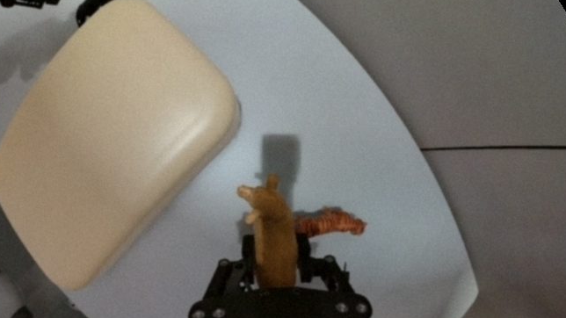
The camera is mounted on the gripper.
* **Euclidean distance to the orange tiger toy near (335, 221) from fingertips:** 0.122 meters
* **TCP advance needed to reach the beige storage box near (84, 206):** 0.037 meters
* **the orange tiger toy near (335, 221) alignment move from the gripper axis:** 0.073 meters to the right and 0.041 meters down
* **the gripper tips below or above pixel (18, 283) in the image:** above
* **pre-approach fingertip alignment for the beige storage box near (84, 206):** 0.193 meters to the left and 0.008 meters up
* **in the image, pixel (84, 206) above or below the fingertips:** above
